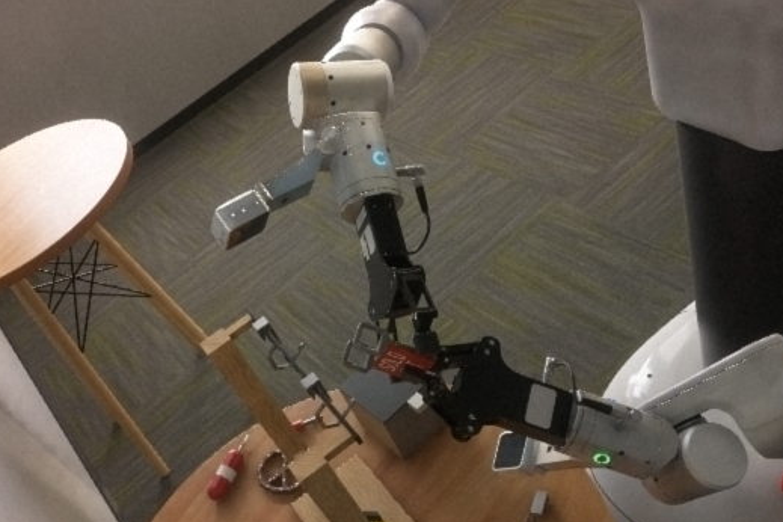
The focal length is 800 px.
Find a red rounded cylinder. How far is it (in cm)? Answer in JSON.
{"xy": [234, 460], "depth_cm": 99.7}
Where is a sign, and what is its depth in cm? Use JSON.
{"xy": [391, 362], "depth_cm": 67.1}
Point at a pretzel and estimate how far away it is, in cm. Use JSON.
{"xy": [281, 489], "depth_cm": 95.6}
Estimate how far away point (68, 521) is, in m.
1.580
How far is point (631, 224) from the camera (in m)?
2.150
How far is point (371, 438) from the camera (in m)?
0.968
